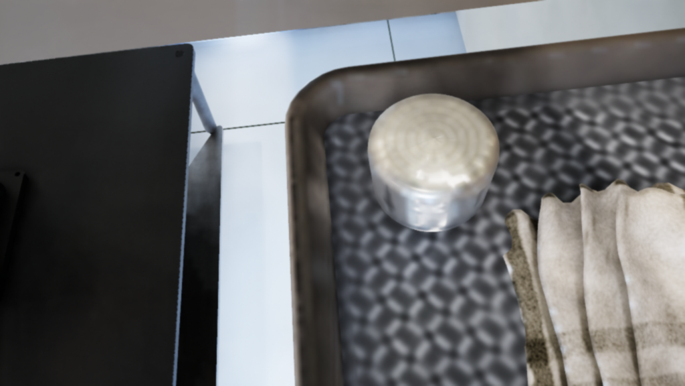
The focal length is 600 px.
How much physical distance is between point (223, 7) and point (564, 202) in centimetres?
15.4

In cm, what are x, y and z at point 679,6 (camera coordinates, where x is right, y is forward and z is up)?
(26.0, 46.0, 14.3)

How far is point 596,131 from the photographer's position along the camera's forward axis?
0.245 metres

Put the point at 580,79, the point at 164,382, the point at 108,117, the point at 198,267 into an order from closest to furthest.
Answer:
the point at 580,79 → the point at 164,382 → the point at 108,117 → the point at 198,267

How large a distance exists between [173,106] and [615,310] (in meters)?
0.680

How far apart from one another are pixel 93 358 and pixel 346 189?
484mm

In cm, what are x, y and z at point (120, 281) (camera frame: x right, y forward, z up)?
(-24.3, 65.6, -9.6)

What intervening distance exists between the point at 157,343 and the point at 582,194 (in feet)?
1.684

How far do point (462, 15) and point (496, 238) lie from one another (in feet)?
3.571

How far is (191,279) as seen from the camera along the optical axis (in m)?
0.837

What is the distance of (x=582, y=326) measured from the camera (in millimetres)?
195

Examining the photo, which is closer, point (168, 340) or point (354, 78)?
point (354, 78)

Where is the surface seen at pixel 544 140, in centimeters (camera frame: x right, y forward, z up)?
(8.2, 24.4, 2.1)

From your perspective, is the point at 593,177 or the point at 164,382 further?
the point at 164,382

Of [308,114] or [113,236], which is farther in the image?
[113,236]

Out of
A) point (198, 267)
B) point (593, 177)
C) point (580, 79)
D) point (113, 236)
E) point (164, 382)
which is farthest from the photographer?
point (198, 267)

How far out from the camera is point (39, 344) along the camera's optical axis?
0.624 m

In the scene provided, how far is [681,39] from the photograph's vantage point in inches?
9.77

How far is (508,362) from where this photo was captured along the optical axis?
19.9cm

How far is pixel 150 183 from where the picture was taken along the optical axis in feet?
2.366

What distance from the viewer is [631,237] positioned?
0.200 meters

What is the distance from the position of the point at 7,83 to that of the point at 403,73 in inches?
29.96

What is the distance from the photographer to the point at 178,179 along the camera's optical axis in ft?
2.366
